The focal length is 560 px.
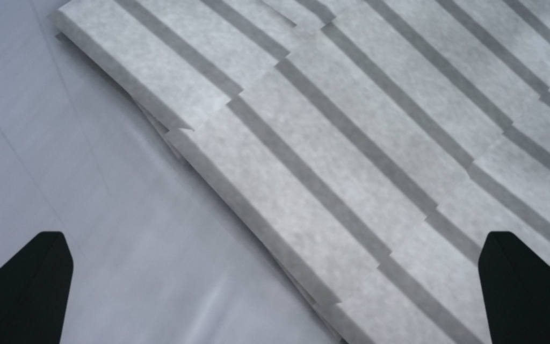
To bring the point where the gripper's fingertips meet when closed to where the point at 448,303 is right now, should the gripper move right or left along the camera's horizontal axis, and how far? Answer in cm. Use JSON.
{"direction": "right", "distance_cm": 5.9}

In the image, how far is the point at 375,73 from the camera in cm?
22.3

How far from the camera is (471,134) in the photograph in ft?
0.717

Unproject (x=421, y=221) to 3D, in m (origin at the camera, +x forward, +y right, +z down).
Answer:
(0.202, 0.053, 0.018)

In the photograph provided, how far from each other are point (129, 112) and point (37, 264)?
0.493 ft

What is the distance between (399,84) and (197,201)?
0.093 meters

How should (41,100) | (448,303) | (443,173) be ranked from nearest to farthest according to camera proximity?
(448,303)
(443,173)
(41,100)

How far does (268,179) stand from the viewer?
20.2cm

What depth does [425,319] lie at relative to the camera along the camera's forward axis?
0.609 ft

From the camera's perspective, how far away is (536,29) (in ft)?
0.800

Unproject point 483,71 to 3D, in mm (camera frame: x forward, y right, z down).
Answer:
(231, 87, -42)

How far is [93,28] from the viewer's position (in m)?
0.230

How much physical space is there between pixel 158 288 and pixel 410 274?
0.088 m

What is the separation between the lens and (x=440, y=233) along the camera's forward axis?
0.199m

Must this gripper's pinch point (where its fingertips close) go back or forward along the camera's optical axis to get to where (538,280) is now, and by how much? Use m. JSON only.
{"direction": "back", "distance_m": 0.017}

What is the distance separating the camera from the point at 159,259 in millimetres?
202

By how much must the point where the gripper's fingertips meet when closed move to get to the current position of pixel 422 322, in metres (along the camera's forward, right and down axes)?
(0.083, 0.049, 0.036)

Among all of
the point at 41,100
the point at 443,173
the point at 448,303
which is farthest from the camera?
the point at 41,100

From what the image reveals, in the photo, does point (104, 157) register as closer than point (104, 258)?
No

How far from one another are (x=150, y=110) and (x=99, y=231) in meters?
0.050

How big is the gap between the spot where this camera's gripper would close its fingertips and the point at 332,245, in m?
0.096

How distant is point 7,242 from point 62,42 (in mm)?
93

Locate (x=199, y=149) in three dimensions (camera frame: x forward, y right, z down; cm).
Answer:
(20.4, -2.8, -0.8)

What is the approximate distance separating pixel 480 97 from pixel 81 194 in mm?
163

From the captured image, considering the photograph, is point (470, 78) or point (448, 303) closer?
point (448, 303)

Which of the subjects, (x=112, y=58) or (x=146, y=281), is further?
(x=112, y=58)

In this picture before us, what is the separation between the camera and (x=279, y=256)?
194 mm
